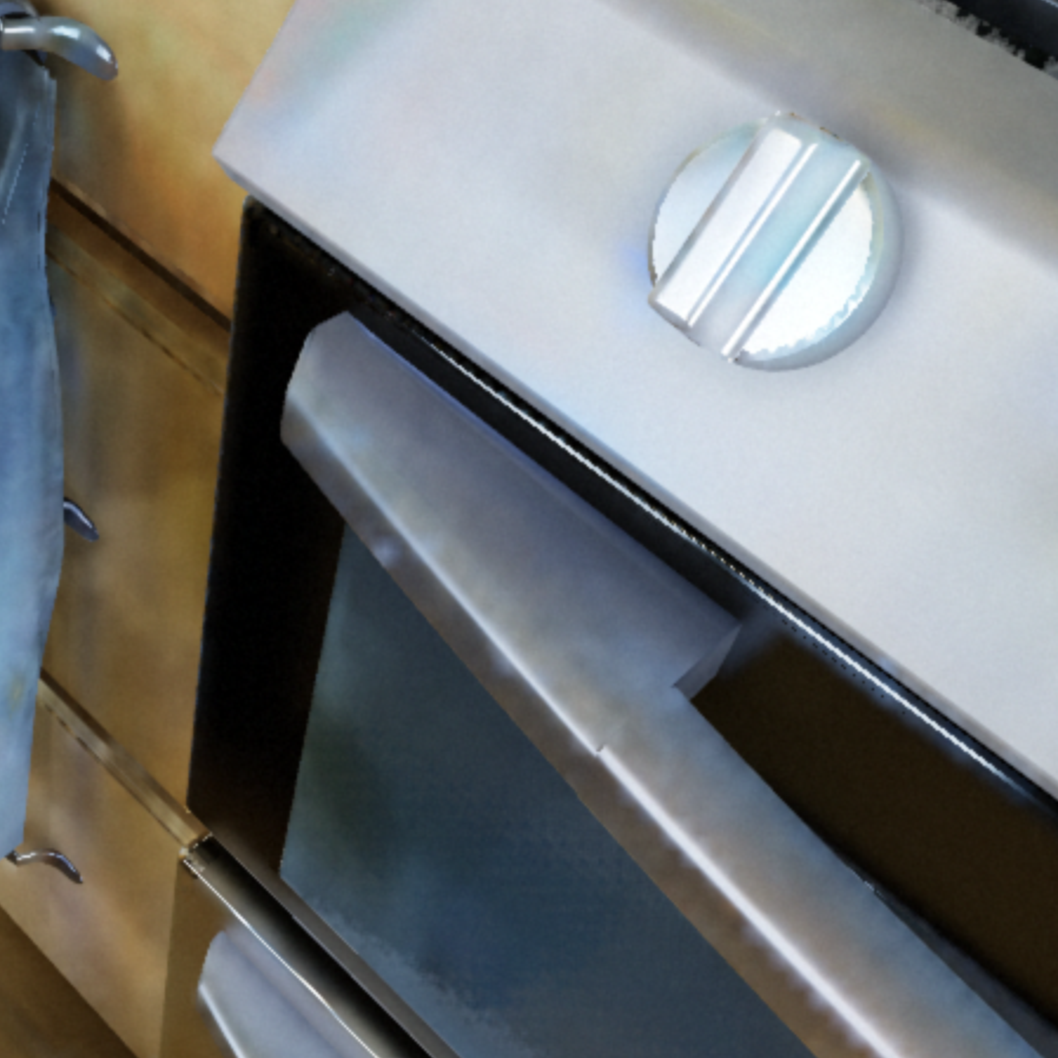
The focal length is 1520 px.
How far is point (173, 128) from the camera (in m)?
0.49
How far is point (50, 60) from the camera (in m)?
0.52
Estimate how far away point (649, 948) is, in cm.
38.7
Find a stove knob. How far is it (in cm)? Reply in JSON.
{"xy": [795, 208], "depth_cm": 25.4}
